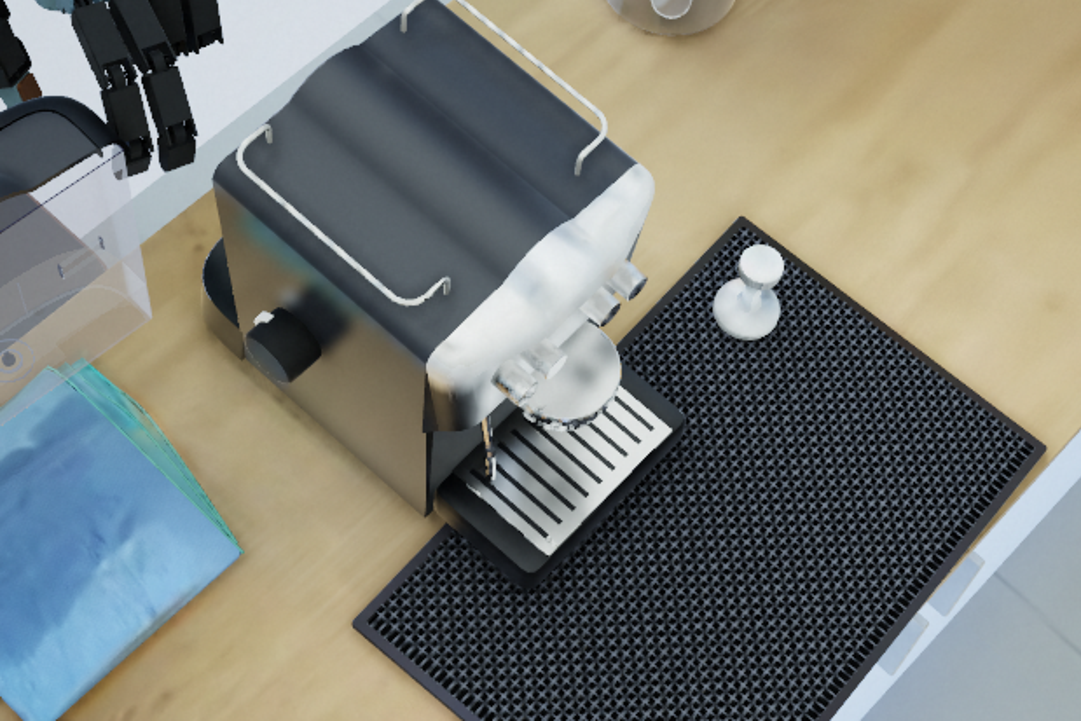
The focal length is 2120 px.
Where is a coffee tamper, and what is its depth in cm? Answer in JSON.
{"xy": [753, 320], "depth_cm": 159.9}
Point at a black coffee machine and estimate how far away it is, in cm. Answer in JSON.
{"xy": [463, 264], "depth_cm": 129.2}
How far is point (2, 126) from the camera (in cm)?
128.1
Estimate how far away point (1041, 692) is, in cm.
238.3
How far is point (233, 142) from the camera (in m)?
2.583
